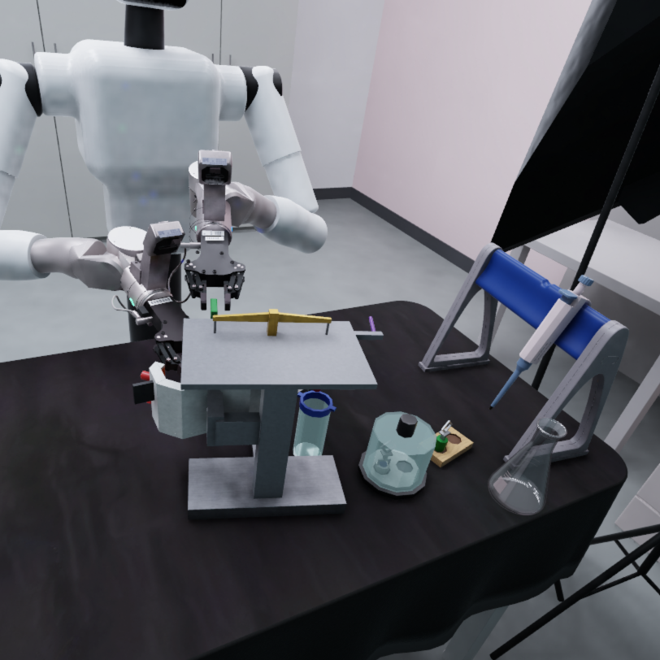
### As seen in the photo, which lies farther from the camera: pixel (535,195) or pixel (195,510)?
Pixel (535,195)

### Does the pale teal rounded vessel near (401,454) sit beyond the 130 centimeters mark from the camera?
No

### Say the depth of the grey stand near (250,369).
60.9 centimeters

